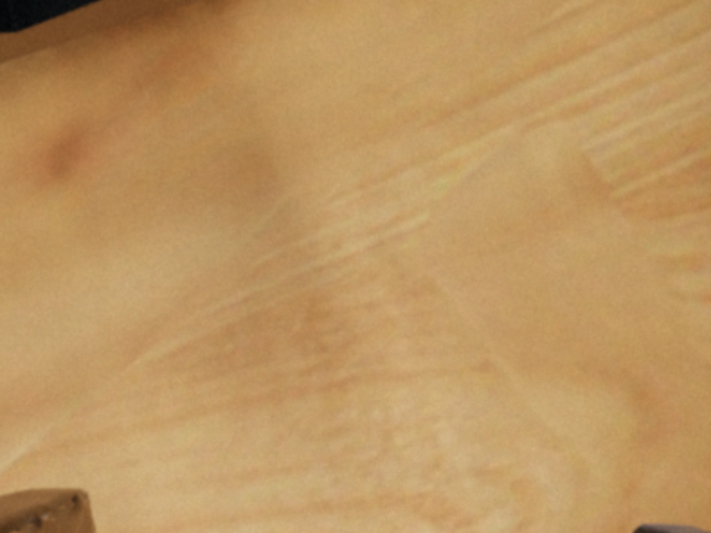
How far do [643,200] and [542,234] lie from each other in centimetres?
1.5

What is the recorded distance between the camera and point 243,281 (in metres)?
0.184

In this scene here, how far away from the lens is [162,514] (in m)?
0.186

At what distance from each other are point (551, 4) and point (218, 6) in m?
0.050

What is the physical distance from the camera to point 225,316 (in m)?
0.184

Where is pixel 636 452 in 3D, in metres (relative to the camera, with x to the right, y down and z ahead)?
(0.041, 0.028, 0.178)

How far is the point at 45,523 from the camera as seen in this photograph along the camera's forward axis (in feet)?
0.272

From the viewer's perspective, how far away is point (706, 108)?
0.176 m

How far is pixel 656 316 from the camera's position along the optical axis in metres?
0.177

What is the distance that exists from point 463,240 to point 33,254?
68 millimetres

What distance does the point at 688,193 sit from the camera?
17.6 centimetres

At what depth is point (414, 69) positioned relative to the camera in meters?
0.180

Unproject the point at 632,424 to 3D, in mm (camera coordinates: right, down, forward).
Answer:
(41, 23, 178)

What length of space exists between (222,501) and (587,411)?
0.058 metres

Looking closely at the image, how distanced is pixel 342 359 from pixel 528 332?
2.8cm

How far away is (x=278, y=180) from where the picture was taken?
0.183 m

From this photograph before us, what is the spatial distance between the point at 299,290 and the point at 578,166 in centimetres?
4.6

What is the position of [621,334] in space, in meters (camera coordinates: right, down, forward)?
(0.039, 0.010, 0.178)
